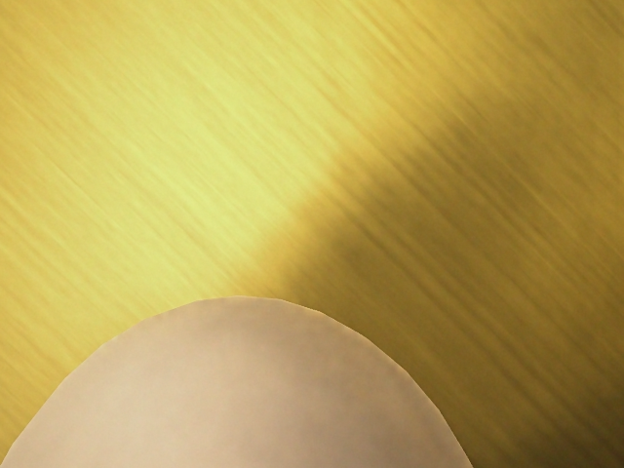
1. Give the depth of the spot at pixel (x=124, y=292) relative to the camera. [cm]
18.6 cm.
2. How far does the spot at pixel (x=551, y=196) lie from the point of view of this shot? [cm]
18.5 cm.
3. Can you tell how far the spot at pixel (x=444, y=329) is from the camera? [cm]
18.8 cm.
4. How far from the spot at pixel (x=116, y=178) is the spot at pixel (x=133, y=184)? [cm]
0.5 cm.
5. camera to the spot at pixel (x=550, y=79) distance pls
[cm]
18.1 cm.
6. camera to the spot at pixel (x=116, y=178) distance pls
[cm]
18.3 cm.
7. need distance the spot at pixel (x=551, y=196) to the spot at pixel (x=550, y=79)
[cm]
3.0 cm.
